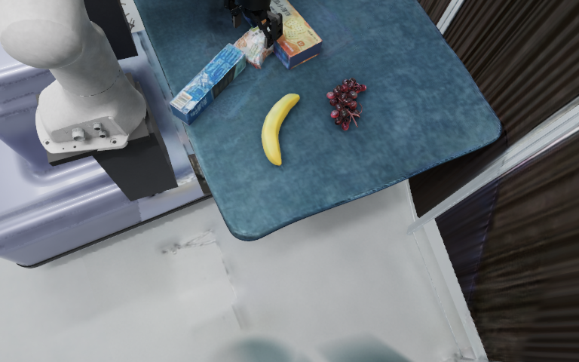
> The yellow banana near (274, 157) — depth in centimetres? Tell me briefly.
Close to 84.9 centimetres.
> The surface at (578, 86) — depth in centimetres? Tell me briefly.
Close to 77.0 centimetres.
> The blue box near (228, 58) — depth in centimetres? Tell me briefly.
Close to 90.1 centimetres.
